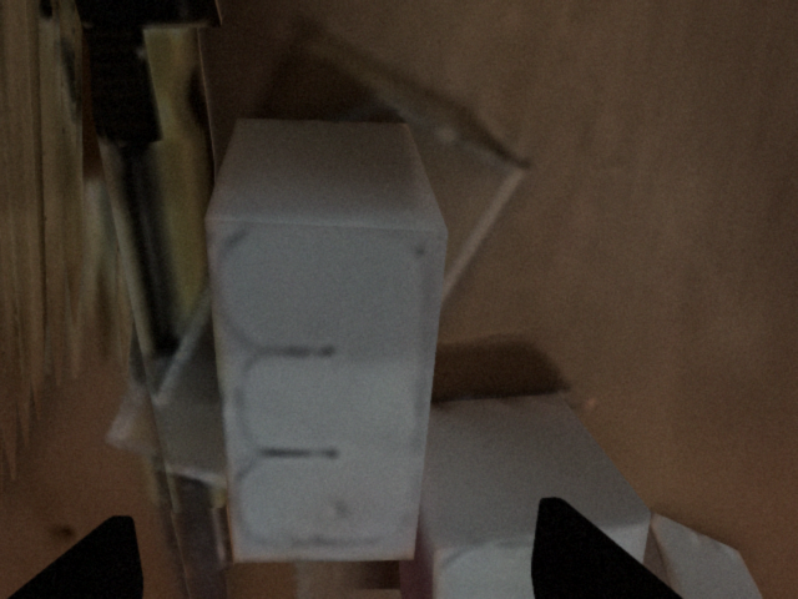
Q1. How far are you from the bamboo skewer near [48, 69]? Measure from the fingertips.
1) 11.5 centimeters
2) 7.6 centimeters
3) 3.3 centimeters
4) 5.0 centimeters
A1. 1

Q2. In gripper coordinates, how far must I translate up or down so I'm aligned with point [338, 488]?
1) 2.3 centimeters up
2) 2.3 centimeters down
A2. 2

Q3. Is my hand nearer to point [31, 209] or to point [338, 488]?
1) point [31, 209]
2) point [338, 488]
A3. 2

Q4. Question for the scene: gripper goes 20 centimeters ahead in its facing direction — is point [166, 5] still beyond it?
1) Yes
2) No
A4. 2

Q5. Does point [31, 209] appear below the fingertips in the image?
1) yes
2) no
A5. 2

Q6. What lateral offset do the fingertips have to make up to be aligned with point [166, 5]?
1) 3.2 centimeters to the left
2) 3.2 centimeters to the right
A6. 1

